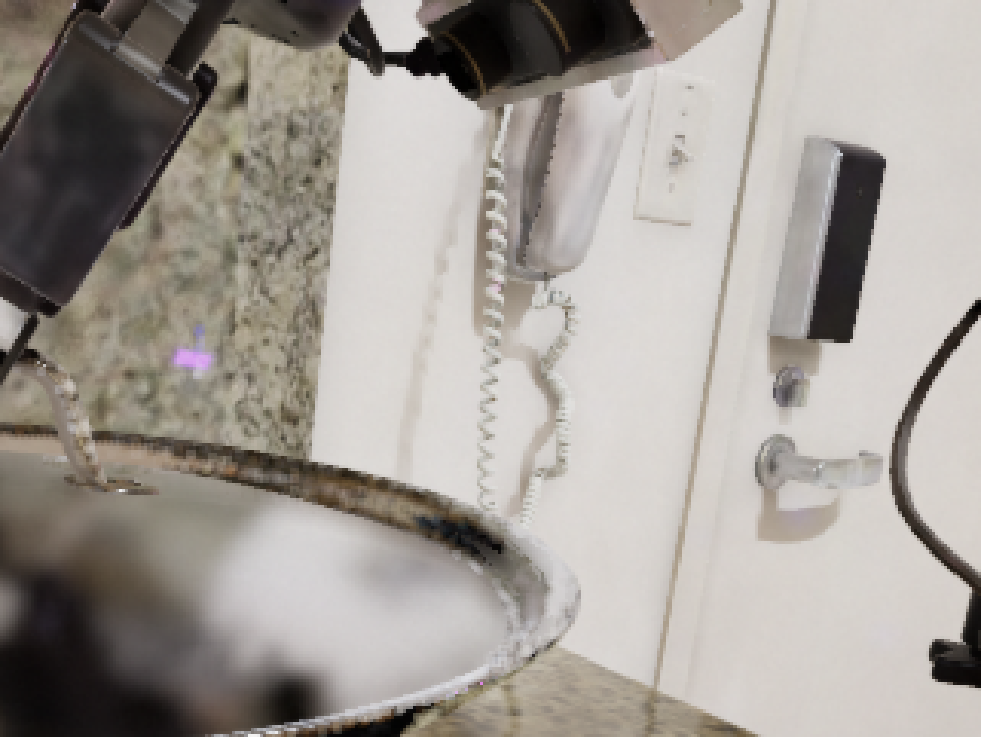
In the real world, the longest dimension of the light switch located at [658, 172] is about 11.5 cm.
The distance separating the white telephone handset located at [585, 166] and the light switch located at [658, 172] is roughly 16.7 cm.
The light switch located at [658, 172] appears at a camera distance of 106.8 cm.
